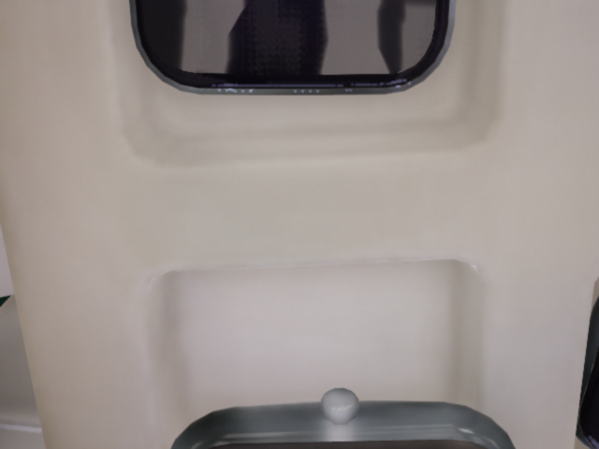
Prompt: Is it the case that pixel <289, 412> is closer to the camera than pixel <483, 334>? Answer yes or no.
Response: yes

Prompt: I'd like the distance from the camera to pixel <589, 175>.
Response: 0.111 m

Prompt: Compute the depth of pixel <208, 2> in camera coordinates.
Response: 0.105 m

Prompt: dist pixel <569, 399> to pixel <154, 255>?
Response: 0.077 m

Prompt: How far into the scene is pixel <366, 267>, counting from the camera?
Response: 0.131 m

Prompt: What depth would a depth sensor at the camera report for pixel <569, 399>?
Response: 0.126 m

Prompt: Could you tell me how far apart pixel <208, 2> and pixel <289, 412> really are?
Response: 0.060 m

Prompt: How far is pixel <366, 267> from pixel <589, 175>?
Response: 0.042 m

